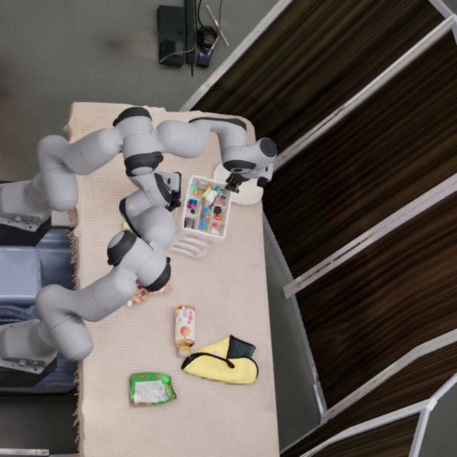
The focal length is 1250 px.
Measure the width of the green snack packet at (144, 388) from the image.
Answer:
0.15 m.
What is the maximum extent of the black rectangular box at (169, 38)?
Answer:
0.29 m.
will need to grip the black rectangular box at (169, 38), how wide is it
Answer:
0.12 m.
Guess how far the black rectangular box at (169, 38) is from the lens.
Answer:
5.62 m.
I'd like to know the distance between the black rectangular box at (169, 38) and the green snack packet at (144, 388).
Answer:
1.92 m.
